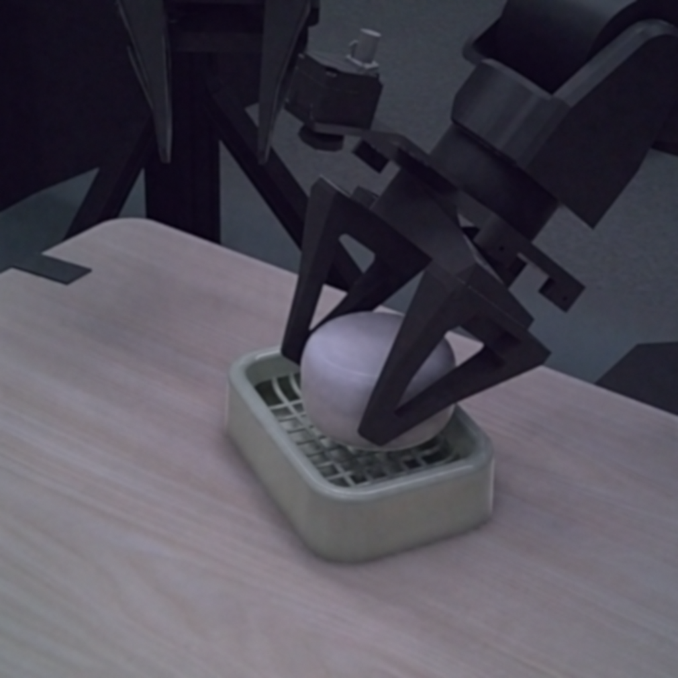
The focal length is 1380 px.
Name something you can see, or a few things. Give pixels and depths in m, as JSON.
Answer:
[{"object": "light green basket", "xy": [357, 510], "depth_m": 0.553}]

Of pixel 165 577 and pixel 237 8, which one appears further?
pixel 237 8

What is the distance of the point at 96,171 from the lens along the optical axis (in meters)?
2.372

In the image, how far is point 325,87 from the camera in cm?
49.5

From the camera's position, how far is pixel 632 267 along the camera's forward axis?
212.4 centimetres

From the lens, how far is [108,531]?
58.0 centimetres

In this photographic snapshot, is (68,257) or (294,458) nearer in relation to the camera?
(294,458)

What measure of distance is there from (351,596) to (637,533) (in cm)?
13.0

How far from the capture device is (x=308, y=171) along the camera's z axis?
7.860 ft

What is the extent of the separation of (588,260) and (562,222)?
13.2 cm

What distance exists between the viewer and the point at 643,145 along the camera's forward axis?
55.0 cm

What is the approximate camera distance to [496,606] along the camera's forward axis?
547mm

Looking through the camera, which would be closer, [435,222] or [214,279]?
[435,222]

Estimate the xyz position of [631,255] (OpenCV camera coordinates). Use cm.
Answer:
(45.7, -13.0, 215.6)

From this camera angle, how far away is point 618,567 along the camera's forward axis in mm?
569

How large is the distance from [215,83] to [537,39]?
1.421 metres

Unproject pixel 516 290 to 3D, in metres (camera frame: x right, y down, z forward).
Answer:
(0.264, -0.071, 2.049)

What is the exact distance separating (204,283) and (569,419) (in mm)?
223
